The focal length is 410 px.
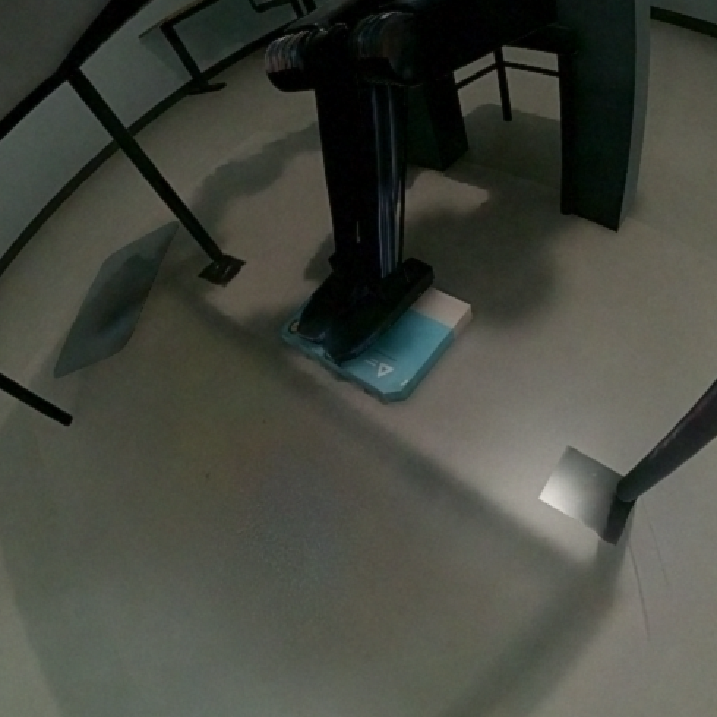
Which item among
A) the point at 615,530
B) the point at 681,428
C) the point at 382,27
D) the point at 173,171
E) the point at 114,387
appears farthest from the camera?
the point at 173,171

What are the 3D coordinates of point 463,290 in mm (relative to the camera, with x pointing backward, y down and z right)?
(-820, -142, 215)

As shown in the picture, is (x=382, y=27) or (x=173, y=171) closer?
(x=382, y=27)

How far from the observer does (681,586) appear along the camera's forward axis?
1.356ft

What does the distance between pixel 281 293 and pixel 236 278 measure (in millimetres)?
186

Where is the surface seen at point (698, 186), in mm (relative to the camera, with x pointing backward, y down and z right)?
(-773, -485, 914)

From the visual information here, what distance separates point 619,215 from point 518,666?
87.9 centimetres

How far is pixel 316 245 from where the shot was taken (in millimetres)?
1044

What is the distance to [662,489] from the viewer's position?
1.646 ft

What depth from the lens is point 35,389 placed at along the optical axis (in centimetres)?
122.2

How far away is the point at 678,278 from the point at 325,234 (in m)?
0.861

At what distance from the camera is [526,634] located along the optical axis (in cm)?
46.5

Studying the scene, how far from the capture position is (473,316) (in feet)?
2.557

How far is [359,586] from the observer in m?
0.581

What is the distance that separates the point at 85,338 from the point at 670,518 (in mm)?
1678

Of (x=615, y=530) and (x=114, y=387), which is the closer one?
(x=615, y=530)

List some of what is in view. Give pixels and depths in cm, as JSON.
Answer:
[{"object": "blue box", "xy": [428, 327], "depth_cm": 75.3}]

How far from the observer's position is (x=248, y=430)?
0.805m
